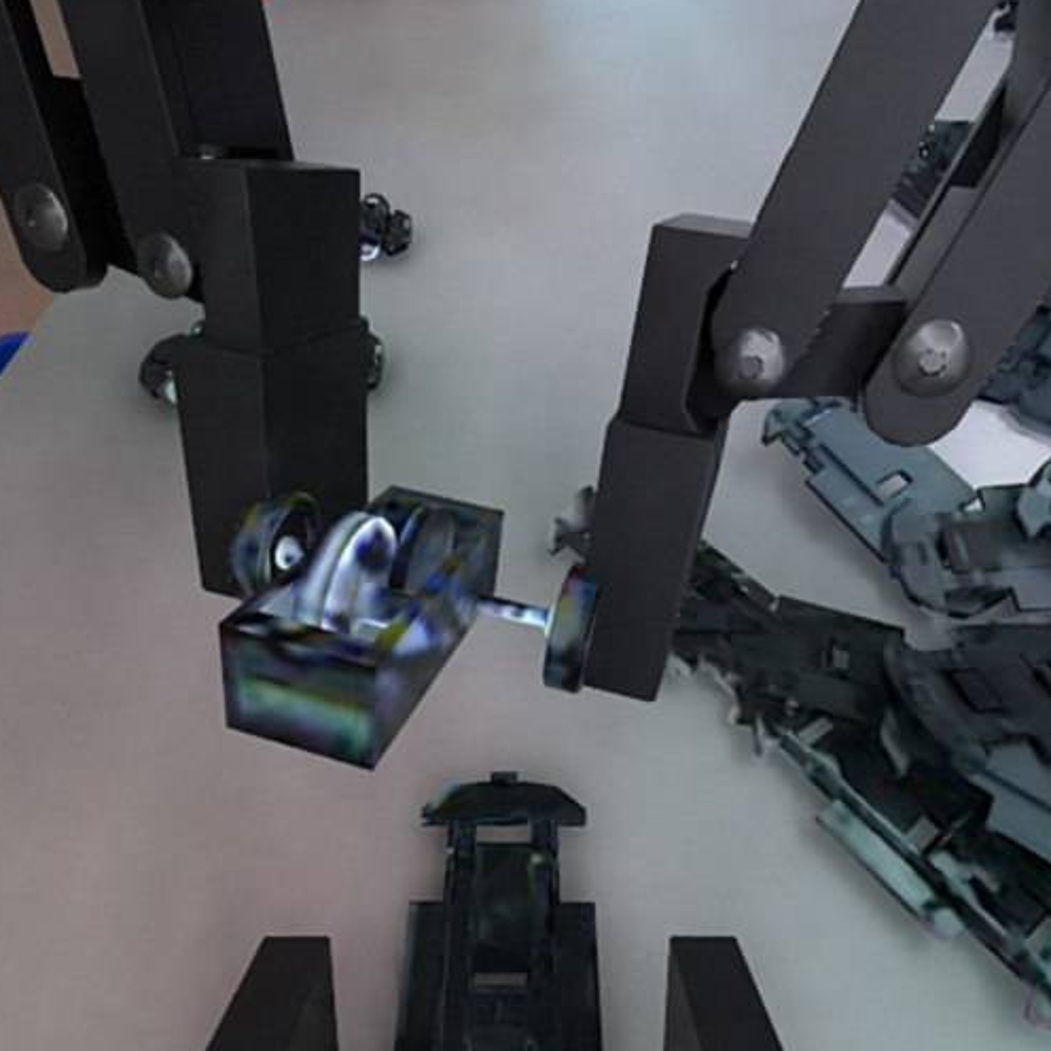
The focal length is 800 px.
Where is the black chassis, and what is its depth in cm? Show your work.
Pixel: (446, 941)
Opposite edges: (404, 946), (597, 949)
Size in the image = sqrt((597 - 404)**2 + (949 - 946)**2) = 193 px
Actual size ~ 3.0 cm
Distance = focal length * actual size / size in the image = 800 * 3.0 / 193 = 12.4 cm
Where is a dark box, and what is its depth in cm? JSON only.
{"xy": [395, 632], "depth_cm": 4.7}
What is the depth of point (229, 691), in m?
0.05
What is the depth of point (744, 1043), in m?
0.07
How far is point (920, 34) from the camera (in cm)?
4.0
